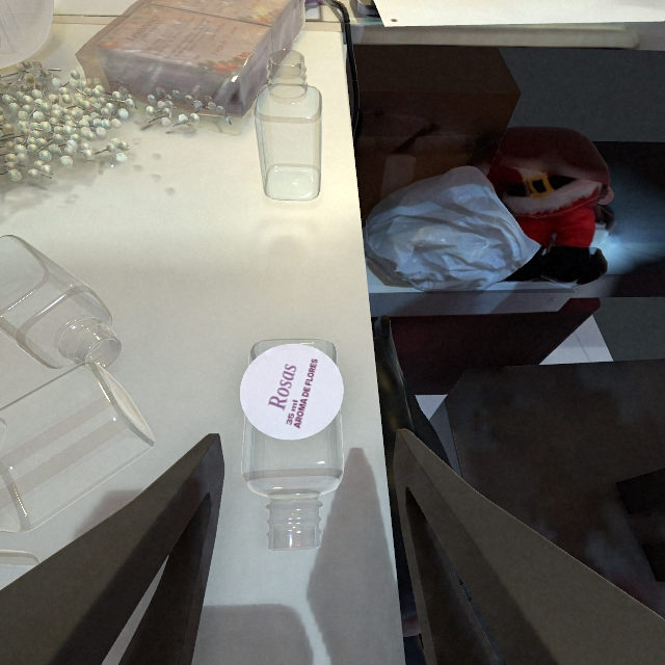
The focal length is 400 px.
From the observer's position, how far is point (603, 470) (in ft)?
2.28

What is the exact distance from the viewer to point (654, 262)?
683 millimetres

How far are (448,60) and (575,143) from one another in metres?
0.28

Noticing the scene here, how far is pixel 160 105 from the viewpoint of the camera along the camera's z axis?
22.5cm

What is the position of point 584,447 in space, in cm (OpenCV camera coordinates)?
(45.2, 20.6, 71.5)

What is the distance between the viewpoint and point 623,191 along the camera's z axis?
0.78 m

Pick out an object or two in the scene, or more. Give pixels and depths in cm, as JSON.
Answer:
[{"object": "clear bottle", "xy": [265, 467], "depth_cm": 10.5}, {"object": "round white label", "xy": [298, 379], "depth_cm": 11.7}, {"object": "white plastic bag", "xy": [419, 243], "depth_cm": 57.1}]

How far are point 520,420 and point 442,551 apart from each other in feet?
2.40

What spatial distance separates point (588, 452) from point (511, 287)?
0.34m

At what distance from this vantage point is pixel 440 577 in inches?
3.46

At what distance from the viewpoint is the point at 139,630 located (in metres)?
0.08

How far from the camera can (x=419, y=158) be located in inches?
23.23

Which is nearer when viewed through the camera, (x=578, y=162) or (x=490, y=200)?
(x=490, y=200)

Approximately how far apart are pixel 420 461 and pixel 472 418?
0.70 meters

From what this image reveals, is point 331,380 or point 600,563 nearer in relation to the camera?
point 331,380

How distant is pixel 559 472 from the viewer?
69.0cm

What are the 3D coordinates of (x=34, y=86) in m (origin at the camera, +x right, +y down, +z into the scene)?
(-0.174, -0.144, 0.233)

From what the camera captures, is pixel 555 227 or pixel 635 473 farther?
pixel 635 473
